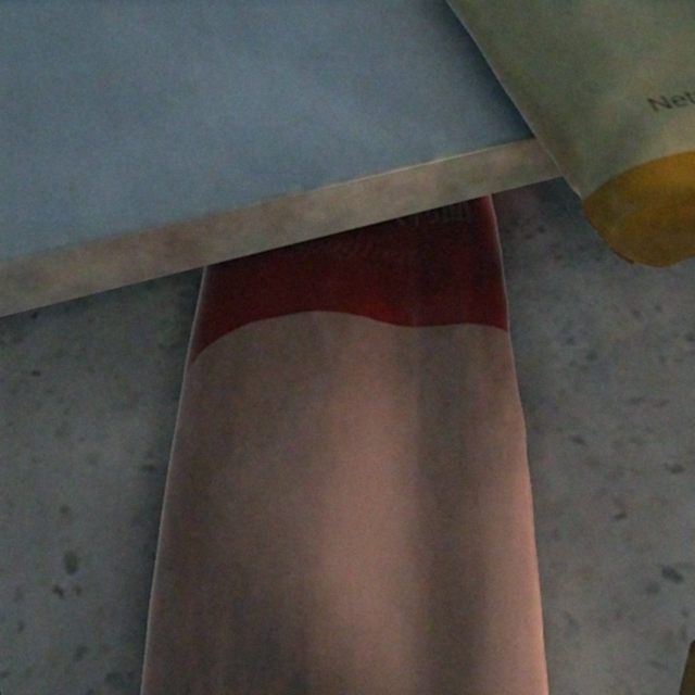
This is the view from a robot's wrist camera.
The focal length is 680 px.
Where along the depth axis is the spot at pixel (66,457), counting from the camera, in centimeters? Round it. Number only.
17
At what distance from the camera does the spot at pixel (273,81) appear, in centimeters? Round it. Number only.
14
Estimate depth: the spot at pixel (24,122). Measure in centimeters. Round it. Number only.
14
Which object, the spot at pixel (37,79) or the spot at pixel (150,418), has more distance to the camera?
spot at pixel (150,418)
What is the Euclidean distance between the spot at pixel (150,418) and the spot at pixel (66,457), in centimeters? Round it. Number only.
2
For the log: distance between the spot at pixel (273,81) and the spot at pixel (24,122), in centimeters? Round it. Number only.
5
